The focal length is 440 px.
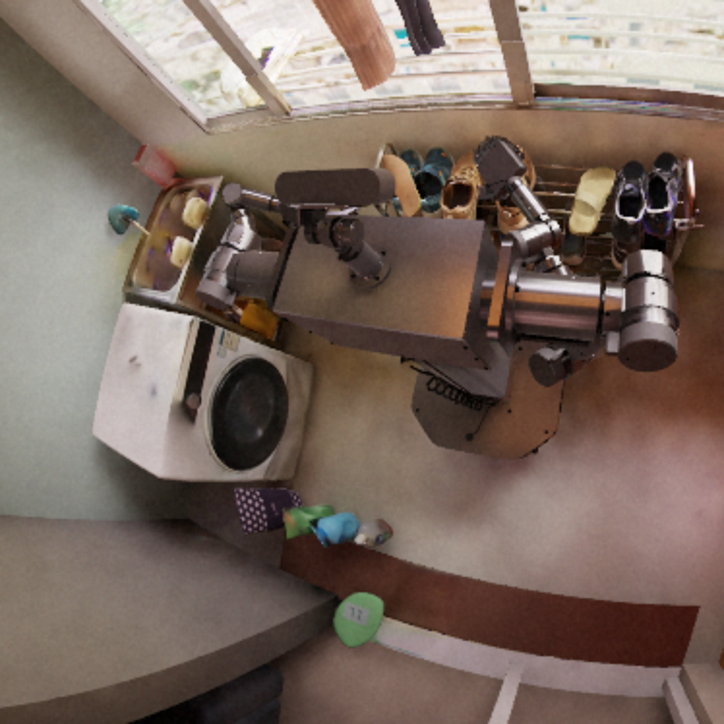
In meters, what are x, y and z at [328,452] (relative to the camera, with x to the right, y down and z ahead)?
(-0.174, 0.443, 2.147)

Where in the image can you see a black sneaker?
(657, 223)

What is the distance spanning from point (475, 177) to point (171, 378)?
48.83 inches

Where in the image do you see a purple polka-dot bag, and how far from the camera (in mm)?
[252, 512], 1839 mm

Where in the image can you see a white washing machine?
(169, 413)

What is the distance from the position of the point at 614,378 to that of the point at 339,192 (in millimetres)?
1589

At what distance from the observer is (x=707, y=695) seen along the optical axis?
942mm

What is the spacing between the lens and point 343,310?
0.64m

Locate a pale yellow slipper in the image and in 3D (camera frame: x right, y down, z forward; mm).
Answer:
(589, 217), at (595, -371, 998)

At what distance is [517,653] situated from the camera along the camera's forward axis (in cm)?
156.2

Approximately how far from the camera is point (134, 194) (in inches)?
71.64

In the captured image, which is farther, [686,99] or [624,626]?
[624,626]

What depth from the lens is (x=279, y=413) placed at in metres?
1.94

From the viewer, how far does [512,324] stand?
57.8cm

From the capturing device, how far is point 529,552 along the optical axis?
64.91 inches

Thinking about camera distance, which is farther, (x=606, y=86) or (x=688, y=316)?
(x=688, y=316)

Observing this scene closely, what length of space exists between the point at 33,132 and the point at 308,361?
1.71 metres

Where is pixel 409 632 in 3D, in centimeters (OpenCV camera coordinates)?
(15.1, 126.1, 178.7)

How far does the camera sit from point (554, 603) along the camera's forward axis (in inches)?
61.10

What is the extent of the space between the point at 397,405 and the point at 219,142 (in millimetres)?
1397
